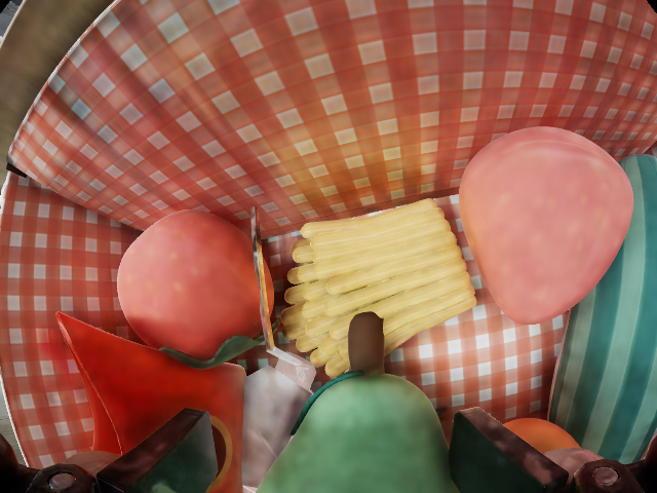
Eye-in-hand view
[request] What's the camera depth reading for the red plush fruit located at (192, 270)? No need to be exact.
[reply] 3 in.
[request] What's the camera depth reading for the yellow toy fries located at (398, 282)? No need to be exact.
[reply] 3 in.
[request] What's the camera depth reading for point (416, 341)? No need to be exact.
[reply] 4 in.
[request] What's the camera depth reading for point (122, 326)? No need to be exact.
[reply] 3 in.
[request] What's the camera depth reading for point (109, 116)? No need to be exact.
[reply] 2 in.
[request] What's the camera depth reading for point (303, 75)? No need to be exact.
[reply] 2 in.
